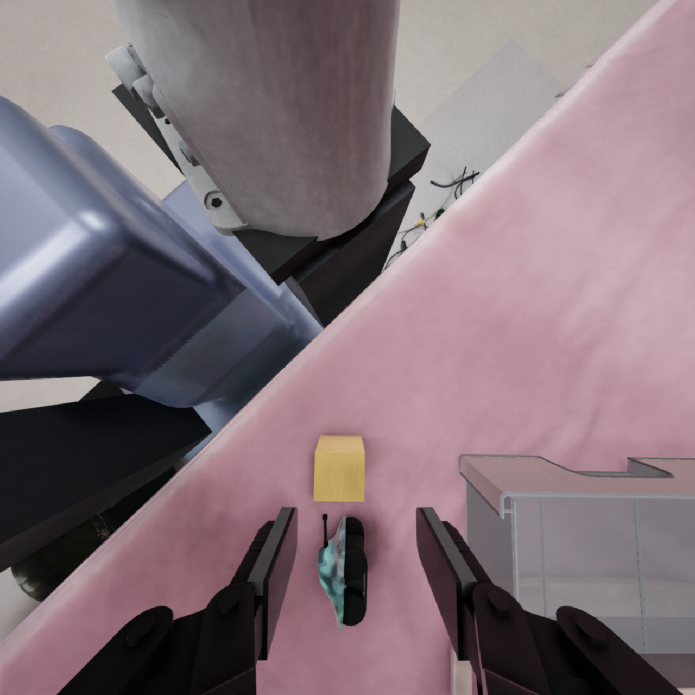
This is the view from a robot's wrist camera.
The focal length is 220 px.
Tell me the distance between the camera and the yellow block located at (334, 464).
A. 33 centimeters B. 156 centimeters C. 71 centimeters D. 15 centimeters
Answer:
D
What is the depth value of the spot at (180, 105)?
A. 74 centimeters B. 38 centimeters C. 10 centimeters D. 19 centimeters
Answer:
C
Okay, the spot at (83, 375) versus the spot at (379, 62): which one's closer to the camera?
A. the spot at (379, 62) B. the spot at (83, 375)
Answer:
A
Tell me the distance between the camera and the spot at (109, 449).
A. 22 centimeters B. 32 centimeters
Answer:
B
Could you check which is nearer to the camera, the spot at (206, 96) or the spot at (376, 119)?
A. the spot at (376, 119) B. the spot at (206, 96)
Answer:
B
